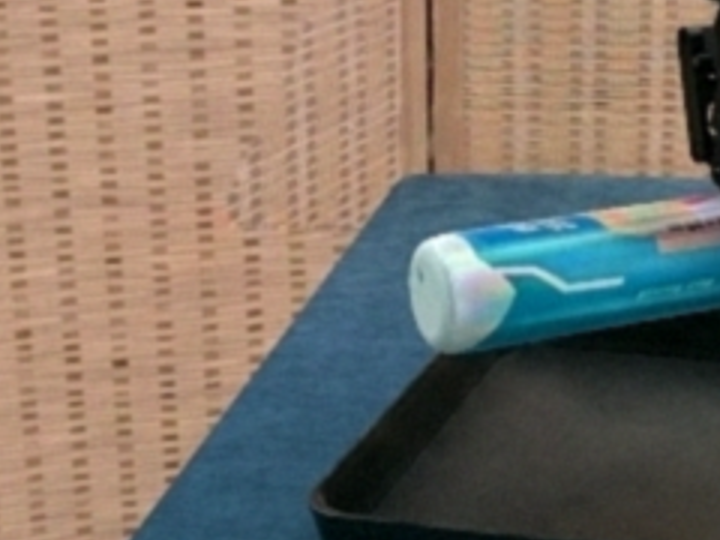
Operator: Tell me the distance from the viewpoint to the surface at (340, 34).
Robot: About 1.583 m
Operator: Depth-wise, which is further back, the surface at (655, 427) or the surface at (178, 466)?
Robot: The surface at (178, 466)
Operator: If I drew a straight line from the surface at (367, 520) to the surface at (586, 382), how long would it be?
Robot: About 0.232 m
